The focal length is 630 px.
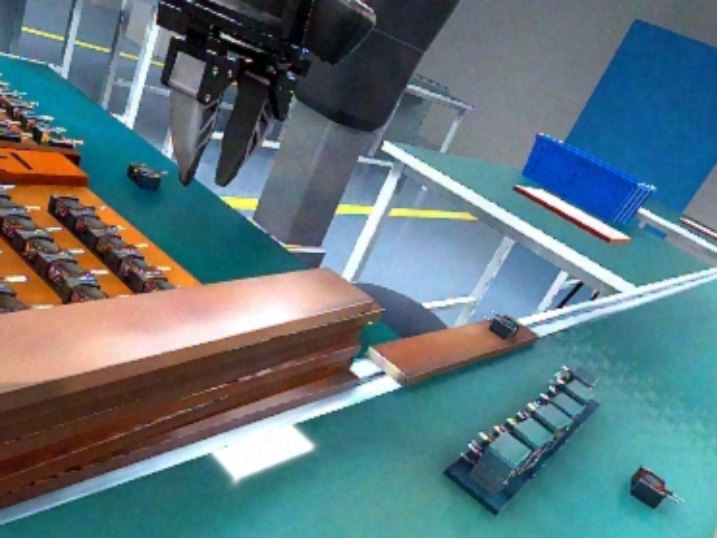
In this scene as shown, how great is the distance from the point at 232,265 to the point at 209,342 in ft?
1.022

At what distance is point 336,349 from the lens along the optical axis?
0.453 m

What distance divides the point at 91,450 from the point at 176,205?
0.441 metres

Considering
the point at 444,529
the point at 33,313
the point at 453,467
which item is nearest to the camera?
the point at 33,313

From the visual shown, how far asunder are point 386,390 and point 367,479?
0.124 metres

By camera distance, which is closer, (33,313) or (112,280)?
(33,313)

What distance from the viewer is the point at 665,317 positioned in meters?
1.238

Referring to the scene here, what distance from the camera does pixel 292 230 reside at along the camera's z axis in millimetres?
1060

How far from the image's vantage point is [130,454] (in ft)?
1.054

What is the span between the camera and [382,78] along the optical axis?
3.192ft

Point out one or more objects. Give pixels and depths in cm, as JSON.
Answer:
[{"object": "dark strip", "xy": [477, 492], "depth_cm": 43.2}]

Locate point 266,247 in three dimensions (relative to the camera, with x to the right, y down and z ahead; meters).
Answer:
(-0.102, -0.021, 0.694)

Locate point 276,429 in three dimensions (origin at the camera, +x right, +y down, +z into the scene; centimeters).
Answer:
(-5.5, 10.8, 41.3)

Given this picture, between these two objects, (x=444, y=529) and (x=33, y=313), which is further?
(x=444, y=529)

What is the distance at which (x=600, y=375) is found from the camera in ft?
2.565

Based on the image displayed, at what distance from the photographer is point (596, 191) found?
7.294ft

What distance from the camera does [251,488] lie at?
0.351 metres

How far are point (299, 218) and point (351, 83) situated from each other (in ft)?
0.751
